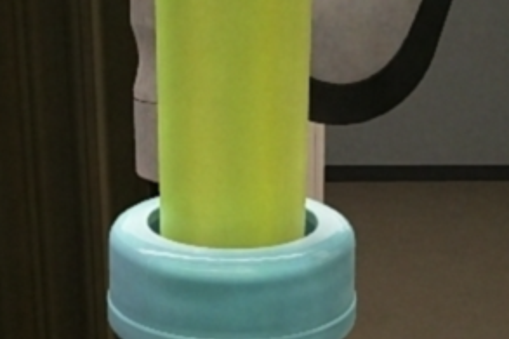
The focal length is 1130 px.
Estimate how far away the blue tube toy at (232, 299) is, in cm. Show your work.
Real span ≈ 3.0 cm
Edges: (107, 299), (356, 299)
Span in pixels = 356 − 107 = 249 px
Depth = focal length × real span ÷ span in pixels = 1130 × 3.0 ÷ 249 = 13.6 cm
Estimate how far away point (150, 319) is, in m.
0.129
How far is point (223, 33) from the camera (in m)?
0.120
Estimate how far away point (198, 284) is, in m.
0.125
